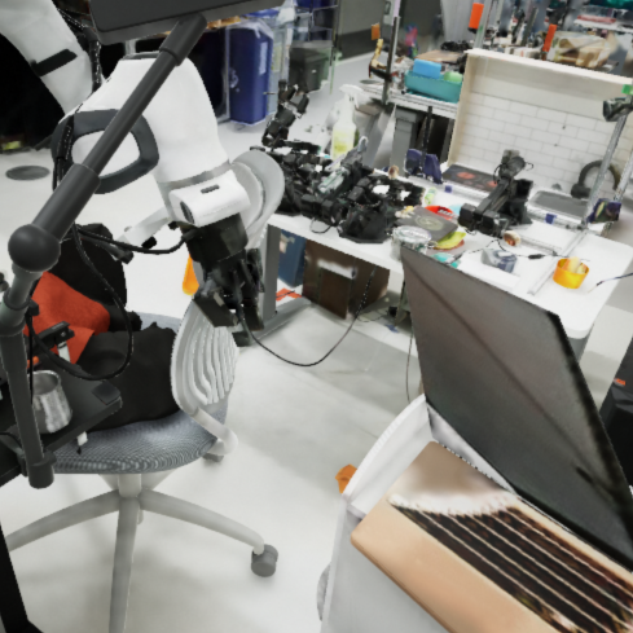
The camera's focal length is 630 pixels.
Q1. I need to know which of the laptop at <517, 368> and the gray chair at <132, 444> is farther from the camera.
A1. The gray chair.

Q2. What's the distance from my viewpoint to pixel <192, 82>, in mm?
A2. Around 669 mm.

Q3. depth from camera for pixel <319, 364>
Use mm.
A3. Around 2327 mm.

Q4. Is the separation between pixel <320, 528> and the camera under 1300 mm?
A4. No.

Q5. In this picture, how far from the camera is pixel <567, 391>, in mm?
A5. Around 676 mm.

Q6. Estimate the camera's range to pixel <130, 398>. Use mm.
A6. Around 1158 mm.

